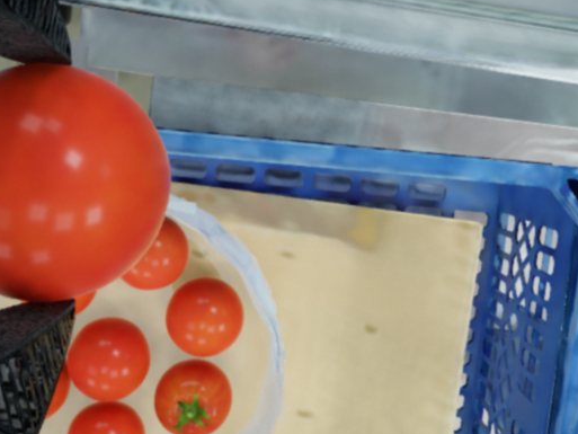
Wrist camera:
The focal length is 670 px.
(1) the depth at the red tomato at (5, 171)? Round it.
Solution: 16 centimetres
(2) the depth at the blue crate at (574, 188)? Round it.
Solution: 40 centimetres
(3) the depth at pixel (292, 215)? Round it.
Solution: 54 centimetres
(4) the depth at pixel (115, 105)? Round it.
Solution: 17 centimetres
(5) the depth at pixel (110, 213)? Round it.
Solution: 17 centimetres
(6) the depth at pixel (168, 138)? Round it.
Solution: 38 centimetres
